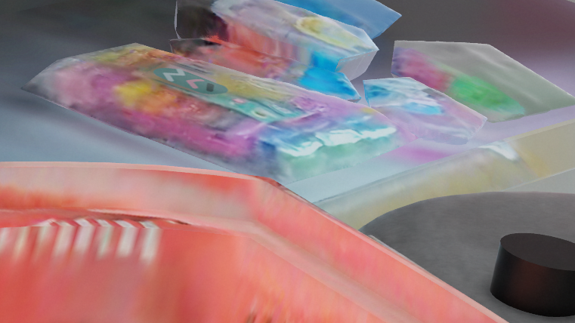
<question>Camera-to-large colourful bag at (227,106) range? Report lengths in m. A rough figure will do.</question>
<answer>Approximately 2.2 m.</answer>
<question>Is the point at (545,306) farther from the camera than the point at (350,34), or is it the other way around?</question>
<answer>Probably the point at (350,34).</answer>
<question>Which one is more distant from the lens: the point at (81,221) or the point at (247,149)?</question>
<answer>The point at (247,149) is the more distant one.</answer>
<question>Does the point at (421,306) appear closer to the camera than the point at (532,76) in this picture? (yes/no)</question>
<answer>yes</answer>
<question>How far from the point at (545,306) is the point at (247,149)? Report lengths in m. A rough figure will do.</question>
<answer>Roughly 0.4 m in a straight line.</answer>
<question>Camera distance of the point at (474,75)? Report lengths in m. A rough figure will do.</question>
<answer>2.5 m.</answer>
